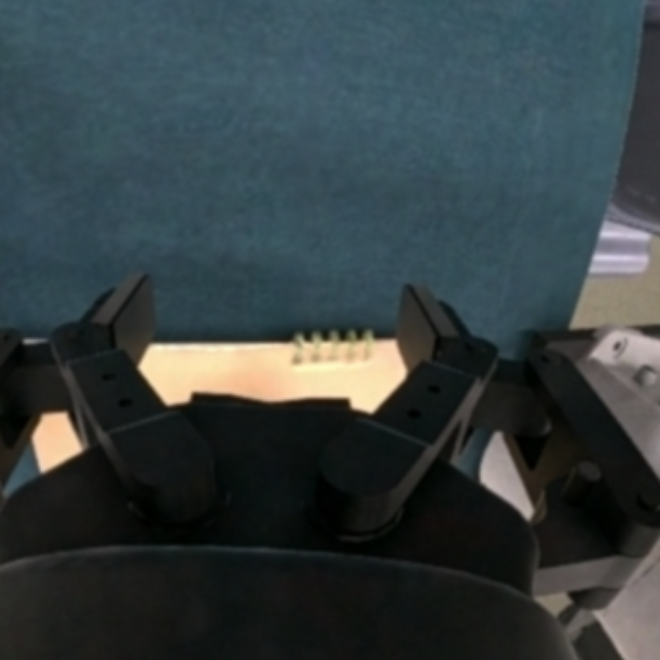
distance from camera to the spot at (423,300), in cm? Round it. 14
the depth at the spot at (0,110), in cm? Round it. 16
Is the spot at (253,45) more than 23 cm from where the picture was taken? No.
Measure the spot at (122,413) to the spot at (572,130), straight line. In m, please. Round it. 0.27
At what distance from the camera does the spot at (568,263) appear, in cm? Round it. 28
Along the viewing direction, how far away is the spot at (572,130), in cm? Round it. 24
